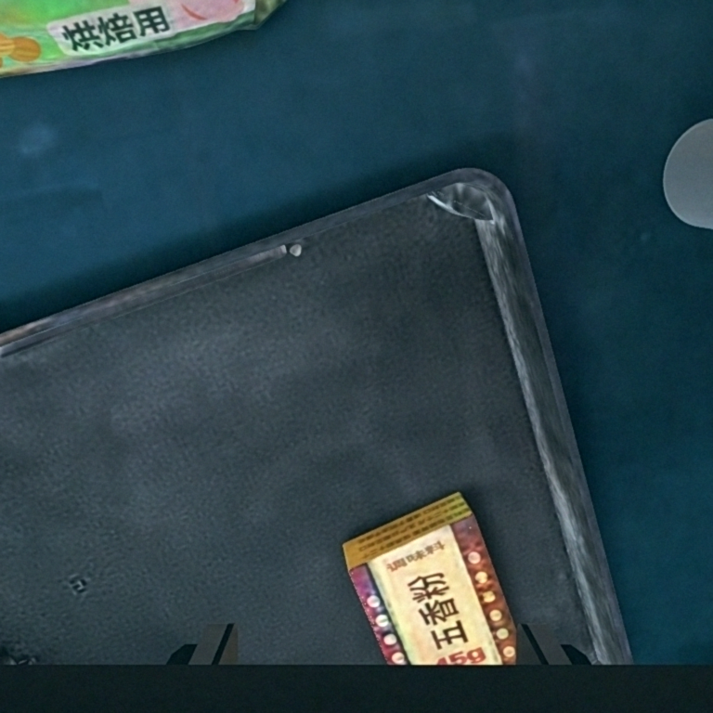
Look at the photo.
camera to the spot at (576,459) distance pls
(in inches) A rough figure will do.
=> about 11 inches
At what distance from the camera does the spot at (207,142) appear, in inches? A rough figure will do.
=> about 10 inches
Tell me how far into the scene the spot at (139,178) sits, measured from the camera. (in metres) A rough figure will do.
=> about 0.25 metres
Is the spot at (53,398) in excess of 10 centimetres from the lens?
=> yes
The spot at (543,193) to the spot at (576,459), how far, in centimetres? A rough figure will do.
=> about 11 centimetres
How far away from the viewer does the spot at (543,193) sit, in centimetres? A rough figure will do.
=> about 28 centimetres
